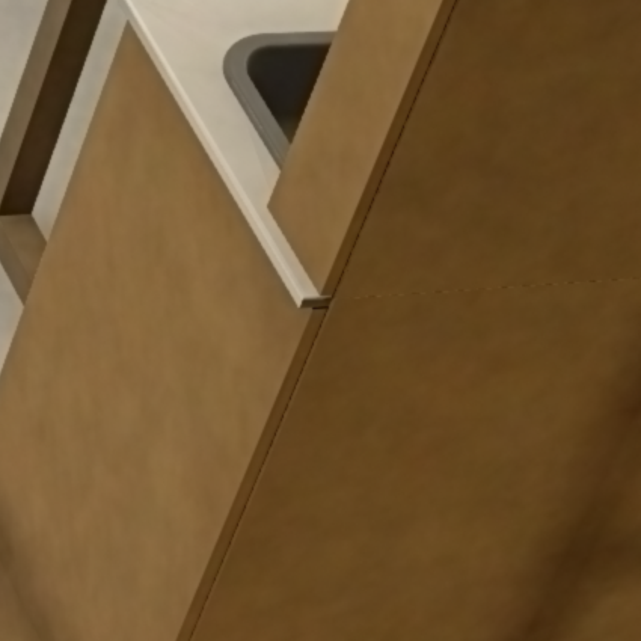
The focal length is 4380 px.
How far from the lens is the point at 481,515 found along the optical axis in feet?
9.123

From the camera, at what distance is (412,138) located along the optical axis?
2495mm

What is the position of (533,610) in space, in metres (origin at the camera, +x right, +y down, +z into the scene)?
(0.140, 0.190, 2.880)

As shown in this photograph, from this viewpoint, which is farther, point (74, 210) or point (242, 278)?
point (74, 210)

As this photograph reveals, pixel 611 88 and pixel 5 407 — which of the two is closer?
pixel 611 88

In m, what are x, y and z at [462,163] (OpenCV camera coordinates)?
(0.082, -0.091, 2.529)

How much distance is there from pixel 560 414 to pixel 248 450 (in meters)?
0.215

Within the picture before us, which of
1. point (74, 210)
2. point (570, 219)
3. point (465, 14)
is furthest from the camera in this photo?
point (74, 210)

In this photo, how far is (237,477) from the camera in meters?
2.662

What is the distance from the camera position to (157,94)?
272.0 centimetres

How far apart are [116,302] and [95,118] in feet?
0.389

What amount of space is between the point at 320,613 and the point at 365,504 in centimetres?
9.8

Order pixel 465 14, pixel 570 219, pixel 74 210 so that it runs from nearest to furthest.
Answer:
pixel 465 14
pixel 570 219
pixel 74 210

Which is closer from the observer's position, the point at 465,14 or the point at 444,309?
the point at 465,14

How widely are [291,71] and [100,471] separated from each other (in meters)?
0.290

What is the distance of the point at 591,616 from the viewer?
9.559ft

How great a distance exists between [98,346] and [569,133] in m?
0.407

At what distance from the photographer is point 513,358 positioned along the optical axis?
2.679m

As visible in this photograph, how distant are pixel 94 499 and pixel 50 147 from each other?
552mm

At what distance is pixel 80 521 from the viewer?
9.340ft

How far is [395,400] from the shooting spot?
2.660m

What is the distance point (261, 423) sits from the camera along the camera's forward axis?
2632 millimetres

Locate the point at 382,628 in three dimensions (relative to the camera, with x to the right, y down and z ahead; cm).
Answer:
(4.0, 19.8, 282.2)
